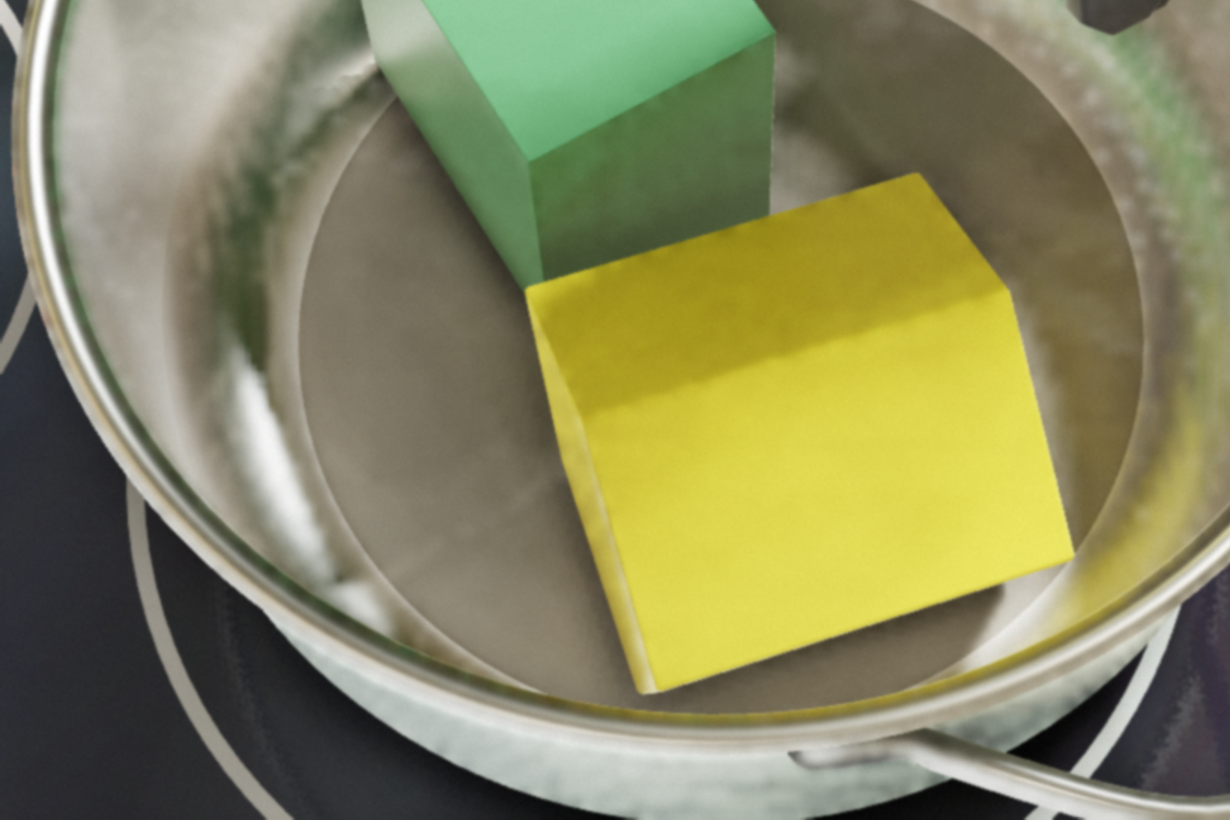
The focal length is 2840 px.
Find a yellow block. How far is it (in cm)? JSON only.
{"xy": [850, 367], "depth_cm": 24.5}
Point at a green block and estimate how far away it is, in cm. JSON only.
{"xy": [552, 94], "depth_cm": 25.7}
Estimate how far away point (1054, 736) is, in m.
0.272
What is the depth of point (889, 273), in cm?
25.3
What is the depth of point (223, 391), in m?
0.283
